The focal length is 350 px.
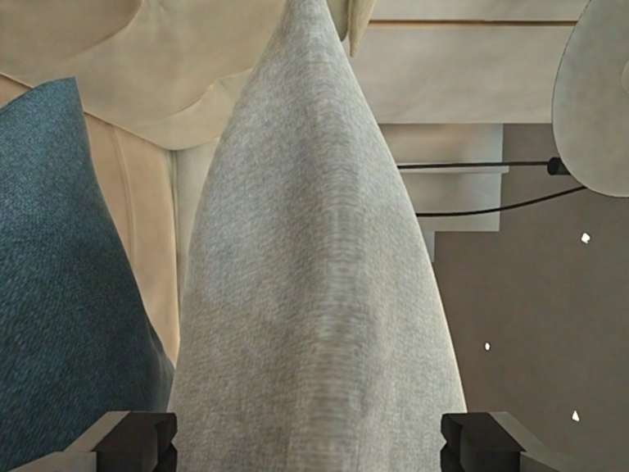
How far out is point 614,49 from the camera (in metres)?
0.658

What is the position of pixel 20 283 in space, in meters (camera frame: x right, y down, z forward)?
(-0.159, 0.026, 0.191)

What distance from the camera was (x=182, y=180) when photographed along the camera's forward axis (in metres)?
0.720

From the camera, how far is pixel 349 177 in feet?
0.384

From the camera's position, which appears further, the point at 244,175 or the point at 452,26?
the point at 452,26

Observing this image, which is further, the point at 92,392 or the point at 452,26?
the point at 452,26

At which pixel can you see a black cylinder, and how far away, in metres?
(556, 170), 1.330 metres

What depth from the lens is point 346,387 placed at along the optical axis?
0.263ft

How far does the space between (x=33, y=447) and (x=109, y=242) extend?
0.462 ft

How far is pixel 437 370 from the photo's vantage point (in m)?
0.138

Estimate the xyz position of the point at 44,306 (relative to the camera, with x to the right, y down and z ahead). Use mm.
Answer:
(-152, 40, 199)

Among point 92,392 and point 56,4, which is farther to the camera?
point 56,4

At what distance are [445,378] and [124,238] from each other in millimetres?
497

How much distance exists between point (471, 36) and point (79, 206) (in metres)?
1.210

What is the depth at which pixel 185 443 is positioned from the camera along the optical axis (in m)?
0.108

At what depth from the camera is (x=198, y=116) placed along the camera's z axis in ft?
1.870

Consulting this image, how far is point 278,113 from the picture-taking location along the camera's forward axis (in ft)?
0.500

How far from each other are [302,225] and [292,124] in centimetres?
5.1
